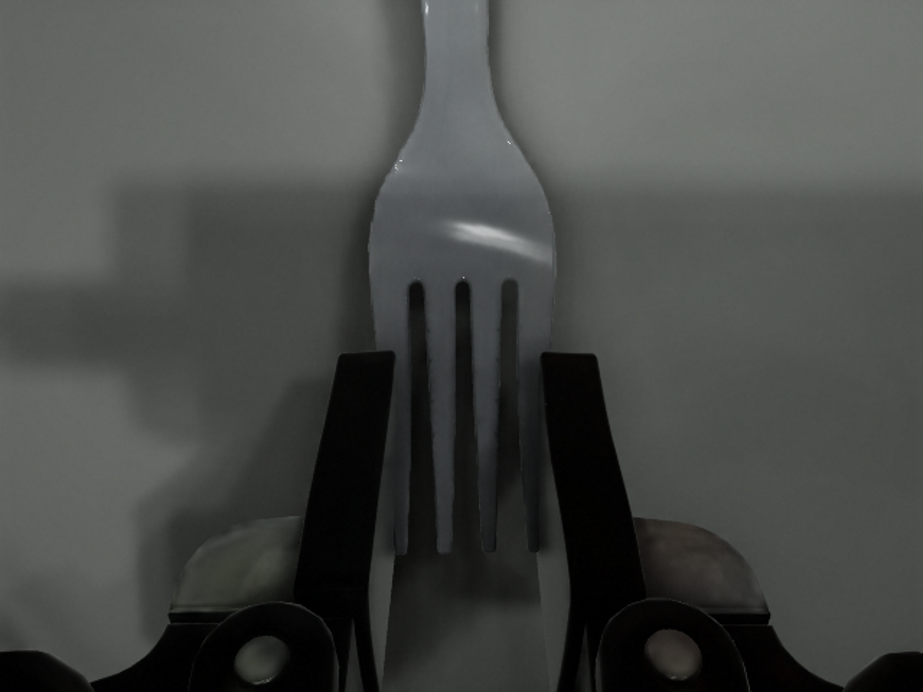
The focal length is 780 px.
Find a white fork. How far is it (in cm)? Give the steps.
Location: (447, 209)
Edge pixels: (369, 278), (556, 275)
Size in pixels = √((556 − 369)² + (278 − 275)²) = 187 px
True size ≈ 2.5 cm
Depth = focal length × true size / size in pixels = 780 × 2.5 / 187 = 10.4 cm
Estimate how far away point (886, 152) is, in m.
0.115
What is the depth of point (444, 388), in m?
0.103
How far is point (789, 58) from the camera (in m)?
0.112
